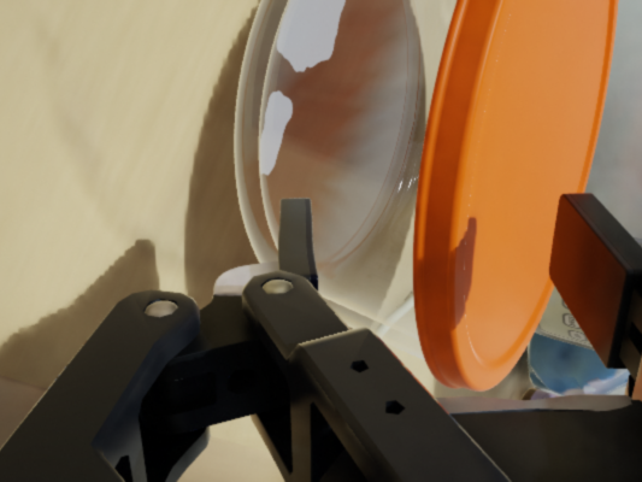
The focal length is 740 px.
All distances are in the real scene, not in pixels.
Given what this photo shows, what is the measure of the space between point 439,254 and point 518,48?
54mm

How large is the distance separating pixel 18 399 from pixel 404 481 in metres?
0.11

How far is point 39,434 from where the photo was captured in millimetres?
89

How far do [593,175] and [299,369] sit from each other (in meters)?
0.27

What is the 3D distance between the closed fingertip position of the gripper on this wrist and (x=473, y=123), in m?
0.03

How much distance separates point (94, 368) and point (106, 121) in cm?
8.0

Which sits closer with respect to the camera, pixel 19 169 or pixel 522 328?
pixel 19 169

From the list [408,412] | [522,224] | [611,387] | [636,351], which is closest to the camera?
[408,412]

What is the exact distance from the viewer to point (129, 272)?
18.3cm

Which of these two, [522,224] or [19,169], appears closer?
[19,169]

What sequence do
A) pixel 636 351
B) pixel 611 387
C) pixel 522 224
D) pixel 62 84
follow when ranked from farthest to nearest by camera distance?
1. pixel 611 387
2. pixel 522 224
3. pixel 62 84
4. pixel 636 351

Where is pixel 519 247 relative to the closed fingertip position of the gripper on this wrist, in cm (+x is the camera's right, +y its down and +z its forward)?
(3.4, 0.5, 5.2)

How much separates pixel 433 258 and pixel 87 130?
0.08 m

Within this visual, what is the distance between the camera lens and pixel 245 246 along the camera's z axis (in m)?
0.23

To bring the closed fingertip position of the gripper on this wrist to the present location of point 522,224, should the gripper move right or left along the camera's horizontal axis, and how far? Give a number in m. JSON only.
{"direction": "right", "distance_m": 0.034}

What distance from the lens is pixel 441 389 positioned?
44.8 cm

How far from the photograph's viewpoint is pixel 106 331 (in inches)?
4.28

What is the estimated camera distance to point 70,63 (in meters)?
0.15

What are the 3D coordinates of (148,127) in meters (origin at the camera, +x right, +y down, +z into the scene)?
(-0.042, -0.027, 0.177)

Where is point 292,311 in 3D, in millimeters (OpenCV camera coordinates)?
(-4, 11, 114)

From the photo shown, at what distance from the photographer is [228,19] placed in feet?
0.64

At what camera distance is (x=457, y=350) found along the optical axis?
0.18 m

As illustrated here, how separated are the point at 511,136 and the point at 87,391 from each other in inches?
5.11

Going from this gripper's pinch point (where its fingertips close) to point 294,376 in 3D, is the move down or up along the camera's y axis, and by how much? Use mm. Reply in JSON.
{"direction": "down", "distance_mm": 22}

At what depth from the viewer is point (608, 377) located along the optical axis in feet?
1.95

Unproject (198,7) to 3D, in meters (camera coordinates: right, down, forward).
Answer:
(-0.031, -0.058, 0.183)

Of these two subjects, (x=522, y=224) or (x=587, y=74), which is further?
(x=587, y=74)
